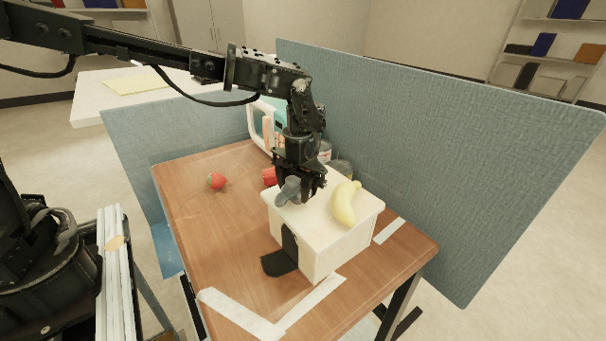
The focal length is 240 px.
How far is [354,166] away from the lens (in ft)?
1.915

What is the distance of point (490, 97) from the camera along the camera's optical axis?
32.2cm

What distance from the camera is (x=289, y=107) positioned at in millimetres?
299

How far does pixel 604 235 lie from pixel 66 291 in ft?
7.349

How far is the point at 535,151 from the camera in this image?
301mm

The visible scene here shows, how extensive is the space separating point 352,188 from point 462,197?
0.182 meters

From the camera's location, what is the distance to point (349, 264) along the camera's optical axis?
16.19 inches

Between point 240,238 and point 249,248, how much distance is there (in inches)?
1.20

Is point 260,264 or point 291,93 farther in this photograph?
point 260,264

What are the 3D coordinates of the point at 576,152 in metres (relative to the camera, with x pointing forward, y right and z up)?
(0.273, 0.306, 0.021)

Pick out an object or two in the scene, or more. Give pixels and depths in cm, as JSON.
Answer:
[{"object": "yellow banana toy", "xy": [340, 191], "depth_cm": 36.4}, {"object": "grey toy", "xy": [294, 184], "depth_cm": 36.2}]

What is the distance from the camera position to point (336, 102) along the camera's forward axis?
56.6 cm

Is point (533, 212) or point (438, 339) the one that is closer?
point (533, 212)

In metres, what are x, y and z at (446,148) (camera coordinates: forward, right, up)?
(0.390, 0.230, 0.036)

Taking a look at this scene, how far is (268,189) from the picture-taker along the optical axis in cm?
41.1

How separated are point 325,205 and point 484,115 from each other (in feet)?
0.835

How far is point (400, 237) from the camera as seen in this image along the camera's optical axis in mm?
462
